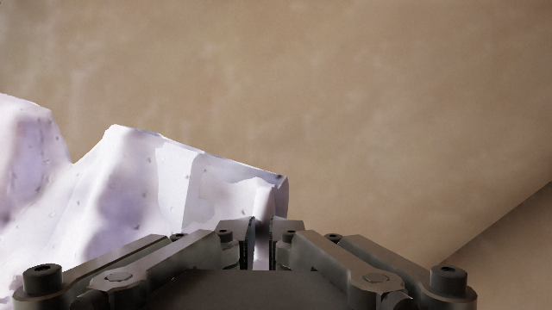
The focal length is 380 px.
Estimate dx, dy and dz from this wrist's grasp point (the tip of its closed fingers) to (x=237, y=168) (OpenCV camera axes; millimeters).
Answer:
(-14, -26, 5)

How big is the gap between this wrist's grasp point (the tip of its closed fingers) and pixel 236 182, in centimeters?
2.4

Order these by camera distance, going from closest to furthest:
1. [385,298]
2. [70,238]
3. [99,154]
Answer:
[385,298], [70,238], [99,154]

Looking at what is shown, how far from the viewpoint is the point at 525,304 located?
3.758 ft

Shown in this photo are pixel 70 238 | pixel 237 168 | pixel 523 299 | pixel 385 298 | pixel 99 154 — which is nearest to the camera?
pixel 385 298

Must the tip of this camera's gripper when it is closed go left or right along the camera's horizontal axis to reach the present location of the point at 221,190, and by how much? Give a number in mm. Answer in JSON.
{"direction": "left", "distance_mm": 23}

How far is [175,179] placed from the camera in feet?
0.680

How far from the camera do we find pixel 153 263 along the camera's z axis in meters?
0.084

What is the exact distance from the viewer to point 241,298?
0.081 m

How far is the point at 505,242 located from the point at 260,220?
1.353m

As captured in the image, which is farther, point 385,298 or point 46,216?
point 46,216

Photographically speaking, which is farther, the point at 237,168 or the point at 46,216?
the point at 46,216

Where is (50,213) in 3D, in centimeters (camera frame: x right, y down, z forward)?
(-14.1, 3.7, 23.7)

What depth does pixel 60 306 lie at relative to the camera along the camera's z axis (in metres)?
0.070

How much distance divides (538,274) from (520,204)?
0.231 metres

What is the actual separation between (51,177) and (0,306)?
0.081 meters

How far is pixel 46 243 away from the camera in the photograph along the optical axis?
0.229 meters

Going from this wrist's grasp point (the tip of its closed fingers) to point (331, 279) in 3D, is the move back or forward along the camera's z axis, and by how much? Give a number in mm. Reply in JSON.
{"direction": "back", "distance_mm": 100}

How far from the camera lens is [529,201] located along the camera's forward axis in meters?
1.258

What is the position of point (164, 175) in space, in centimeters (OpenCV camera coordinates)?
(-6.3, 1.1, 21.3)

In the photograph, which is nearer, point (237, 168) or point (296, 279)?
point (296, 279)

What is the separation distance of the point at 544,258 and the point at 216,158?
1325 mm

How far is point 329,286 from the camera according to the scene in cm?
8.8

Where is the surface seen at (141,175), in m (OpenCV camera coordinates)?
(-0.078, 0.012, 0.218)

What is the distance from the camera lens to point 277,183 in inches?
7.41

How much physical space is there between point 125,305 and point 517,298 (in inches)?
55.15
